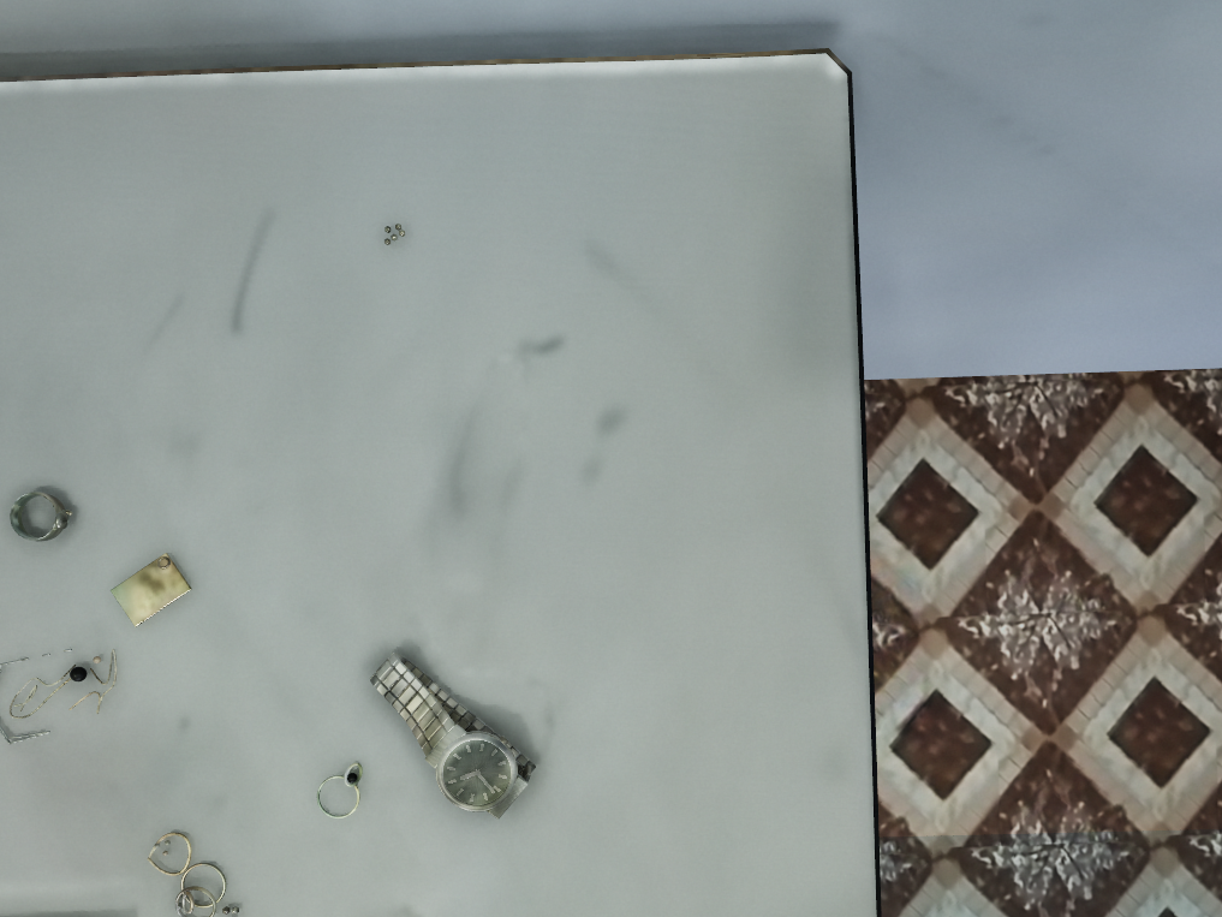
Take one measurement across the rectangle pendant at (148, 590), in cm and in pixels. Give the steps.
Real size ≈ 2.9 cm
Endpoints: (122, 609), (178, 570)
Apparent size = sqrt((178 - 122)^2 + (609 - 570)^2) = 68 px
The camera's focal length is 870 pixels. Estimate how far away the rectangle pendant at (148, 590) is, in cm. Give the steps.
Distance from the camera = focal length * real size / apparent size = 870 * 2.9 / 68 = 37.1 cm
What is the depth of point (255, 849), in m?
0.37
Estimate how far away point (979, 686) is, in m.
1.11
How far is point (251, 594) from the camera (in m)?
0.37
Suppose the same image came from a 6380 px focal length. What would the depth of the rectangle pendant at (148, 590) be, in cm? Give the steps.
Distance from the camera = focal length * real size / apparent size = 6380 * 2.9 / 68 = 272.1 cm
